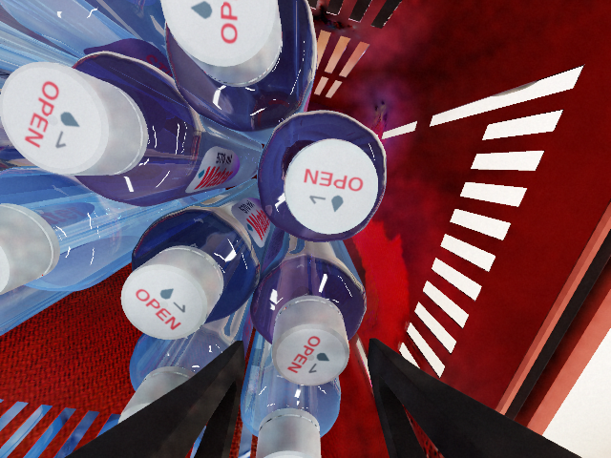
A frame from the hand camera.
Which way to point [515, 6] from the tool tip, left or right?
Right
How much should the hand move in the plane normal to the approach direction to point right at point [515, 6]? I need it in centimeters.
Right 8.9 centimeters, up 14.2 centimeters
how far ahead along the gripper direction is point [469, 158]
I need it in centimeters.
3.9 centimeters
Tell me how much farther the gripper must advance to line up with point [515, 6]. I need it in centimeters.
3.6 centimeters
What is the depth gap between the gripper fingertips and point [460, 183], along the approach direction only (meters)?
0.039 meters
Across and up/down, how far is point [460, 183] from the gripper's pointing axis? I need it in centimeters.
Right 8.0 centimeters, up 6.7 centimeters
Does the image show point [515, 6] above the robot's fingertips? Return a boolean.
True
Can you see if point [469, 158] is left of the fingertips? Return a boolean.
False
